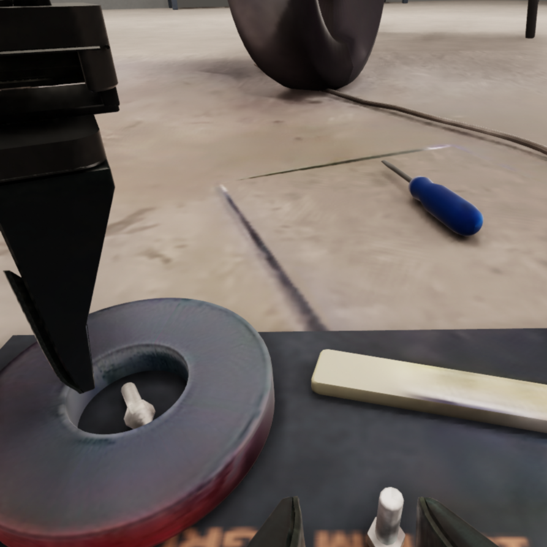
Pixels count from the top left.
**Question:** Gripper-to-silver bolt at (388, 544) alignment offset, please.
[A] 1.1 cm to the right, 2.3 cm down [B] 1.1 cm to the right, 2.3 cm up
**Answer:** A

**Question:** What is the Euclidean distance from the gripper fingertips to the pale yellow bar at (524, 411)?
[A] 4.8 cm [B] 2.6 cm [C] 15.7 cm [D] 8.6 cm
**Answer:** D

**Question:** Within 5 cm, is the end effector aimed at the surface at (457, 230)?
[A] No [B] Yes
**Answer:** A

**Question:** Do you know how far the fingertips are from the surface at (192, 482)?
[A] 8.5 cm [B] 5.3 cm [C] 2.0 cm [D] 3.3 cm
**Answer:** B

**Question:** How much reach is still needed along the approach axis to get level with the silver bolt at (388, 544)?
[A] 2.3 cm [B] 4.5 cm
**Answer:** A

